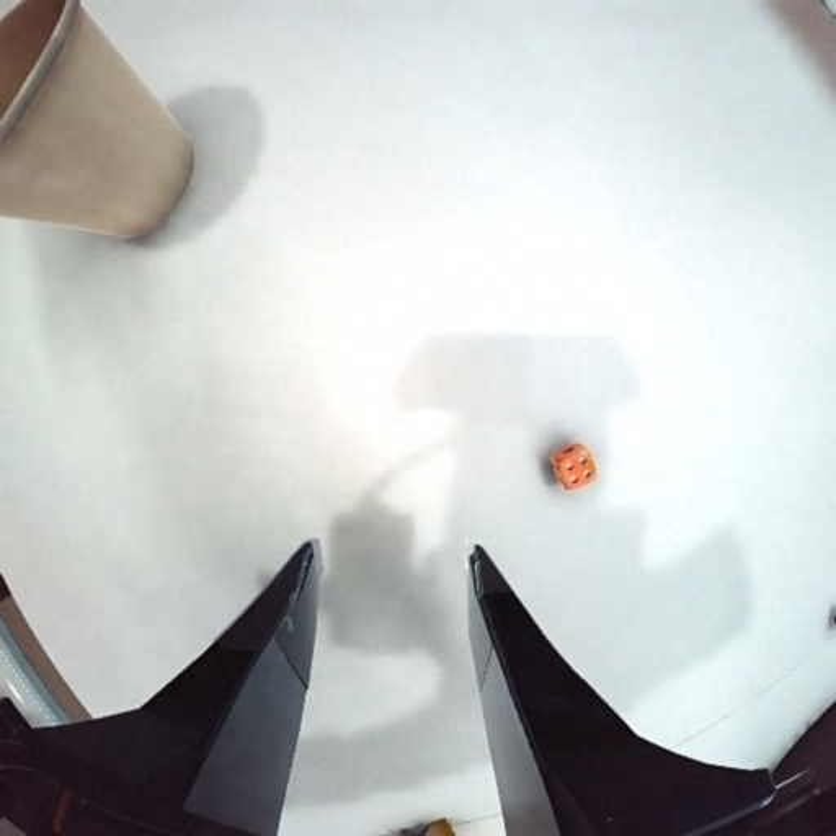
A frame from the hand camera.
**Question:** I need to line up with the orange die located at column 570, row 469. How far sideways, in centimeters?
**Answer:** right by 5.5 centimeters

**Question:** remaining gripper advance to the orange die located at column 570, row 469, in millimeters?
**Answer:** 29 millimeters

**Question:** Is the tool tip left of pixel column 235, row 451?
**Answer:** no

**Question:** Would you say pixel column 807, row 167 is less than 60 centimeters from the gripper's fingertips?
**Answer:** yes

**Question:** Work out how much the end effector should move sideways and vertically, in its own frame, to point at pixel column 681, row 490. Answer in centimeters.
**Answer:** right by 10.8 centimeters and down by 1.0 centimeters

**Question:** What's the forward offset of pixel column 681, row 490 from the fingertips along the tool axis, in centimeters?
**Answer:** 3.2 centimeters

